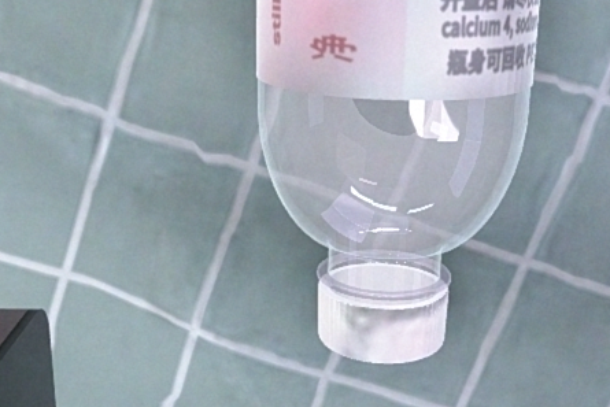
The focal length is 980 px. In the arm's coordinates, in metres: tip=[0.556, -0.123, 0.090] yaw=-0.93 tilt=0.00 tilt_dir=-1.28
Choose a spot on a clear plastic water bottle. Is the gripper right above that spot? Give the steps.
Clear plastic water bottle: pixel (429, 134)
Going straight down, the gripper lands at: (333, 235)
Offset right in the picture ~ 0.019 m
Offset up in the picture ~ 0.023 m
Picture right, in the arm's axes = (cos(yaw), sin(yaw)) = (cos(-0.93), sin(-0.93)) = (0.598, -0.802)
Picture up, in the arm's axes = (-sin(yaw), cos(yaw)) = (0.802, 0.598)
Move = offset right * picture right + offset up * picture up = 0.019 * (0.598, -0.802) + 0.023 * (0.802, 0.598) = (0.030, -0.001) m
Goal = tip + move = (0.556, -0.123) + (0.030, -0.001) = (0.586, -0.124) m
Distance to move = sqrt(0.030**2 + (-0.001)**2) = 0.030 m
Lined up (within 0.02 m)? 0.030 >= 0.02, so no
